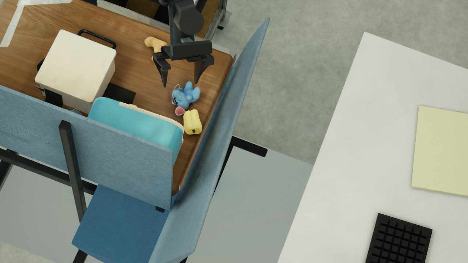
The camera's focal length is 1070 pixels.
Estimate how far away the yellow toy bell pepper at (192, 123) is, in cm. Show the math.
True size ≈ 5.7 cm
Edges: (191, 110), (193, 133)
Size in pixels = √((193 - 191)² + (133 - 110)²) = 23 px
Distance = focal length × true size / size in pixels = 1070 × 5.7 / 23 = 265.2 cm
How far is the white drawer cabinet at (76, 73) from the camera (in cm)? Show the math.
True size ≈ 24.6 cm
Edges: (41, 60), (134, 96)
Size in pixels = √((134 - 41)² + (96 - 60)²) = 100 px
Distance = focal length × true size / size in pixels = 1070 × 24.6 / 100 = 263.2 cm
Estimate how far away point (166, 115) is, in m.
2.605
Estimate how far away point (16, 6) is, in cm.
269.1
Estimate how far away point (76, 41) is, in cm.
255.3
